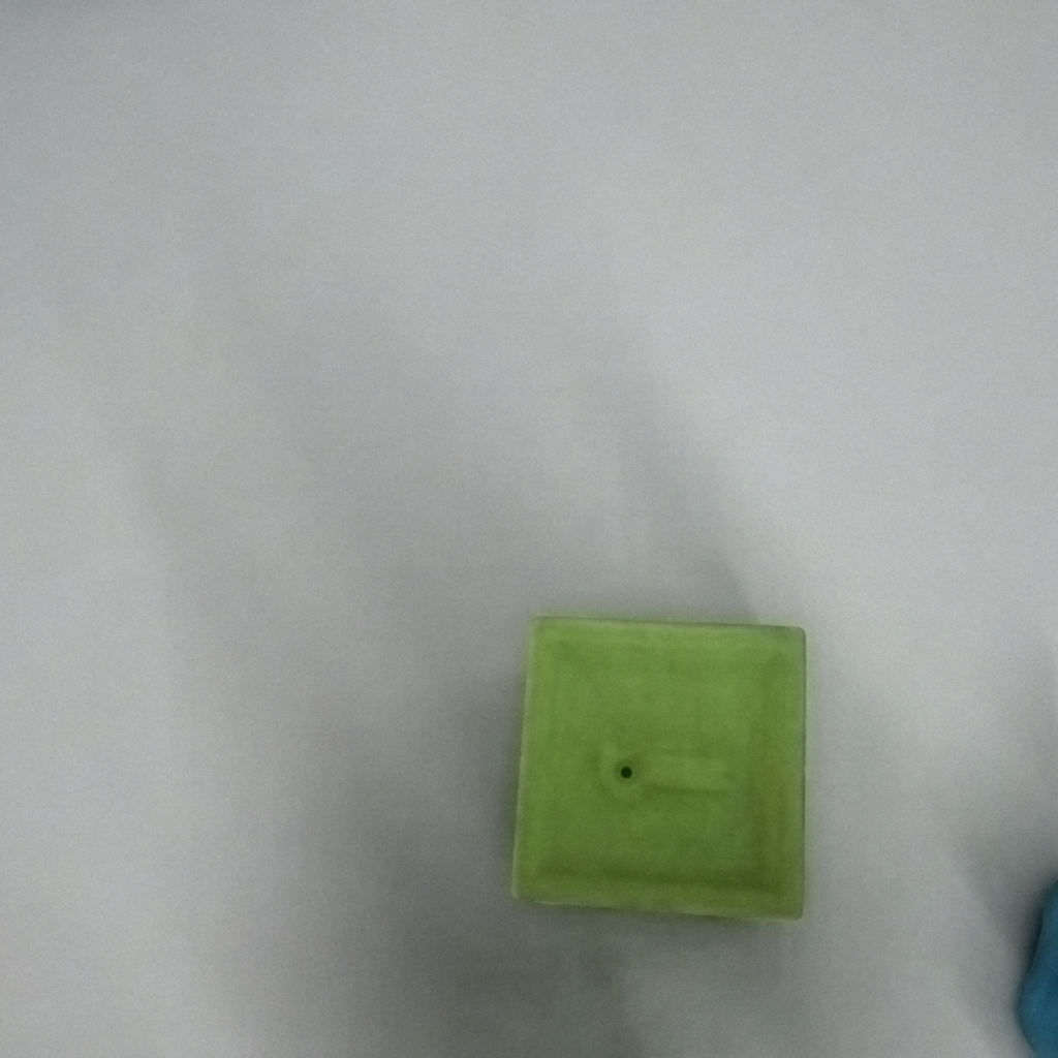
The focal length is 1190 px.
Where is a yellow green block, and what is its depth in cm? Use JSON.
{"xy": [719, 736], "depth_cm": 22.5}
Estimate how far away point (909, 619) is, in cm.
27.9
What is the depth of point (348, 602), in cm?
29.5
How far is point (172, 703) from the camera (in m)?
0.29
